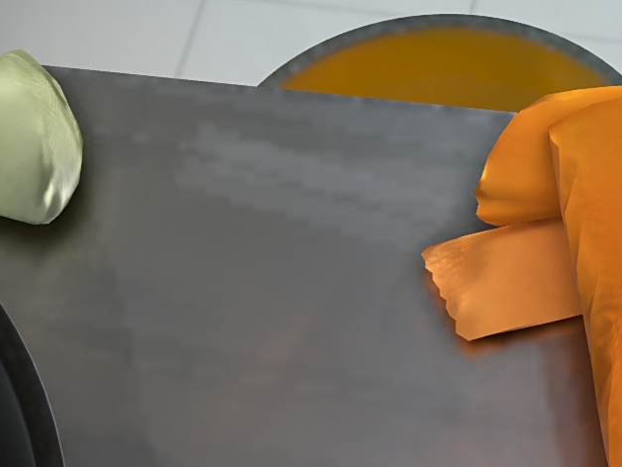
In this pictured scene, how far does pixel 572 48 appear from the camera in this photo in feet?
2.790

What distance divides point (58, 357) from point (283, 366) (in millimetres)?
47

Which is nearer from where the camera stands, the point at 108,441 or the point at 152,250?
the point at 108,441

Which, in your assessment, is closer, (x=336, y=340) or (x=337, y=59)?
(x=336, y=340)

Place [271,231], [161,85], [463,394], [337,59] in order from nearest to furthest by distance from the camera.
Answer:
[463,394] → [271,231] → [161,85] → [337,59]

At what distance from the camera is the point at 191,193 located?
423 mm

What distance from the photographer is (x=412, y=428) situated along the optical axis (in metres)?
0.381

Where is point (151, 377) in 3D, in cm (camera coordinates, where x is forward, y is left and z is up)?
(39.6, 3.2, -2.9)

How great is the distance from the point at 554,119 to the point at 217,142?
82mm

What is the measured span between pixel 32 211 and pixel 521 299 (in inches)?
4.17

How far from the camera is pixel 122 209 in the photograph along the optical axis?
0.423m

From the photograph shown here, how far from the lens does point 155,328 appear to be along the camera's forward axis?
403 millimetres

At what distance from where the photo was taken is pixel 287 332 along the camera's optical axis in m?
0.398

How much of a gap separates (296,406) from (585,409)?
5.8 cm

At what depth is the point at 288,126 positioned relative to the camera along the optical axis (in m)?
0.431

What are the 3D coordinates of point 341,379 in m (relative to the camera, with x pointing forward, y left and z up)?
(0.390, -0.006, -0.029)

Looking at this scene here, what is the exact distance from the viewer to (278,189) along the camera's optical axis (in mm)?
421
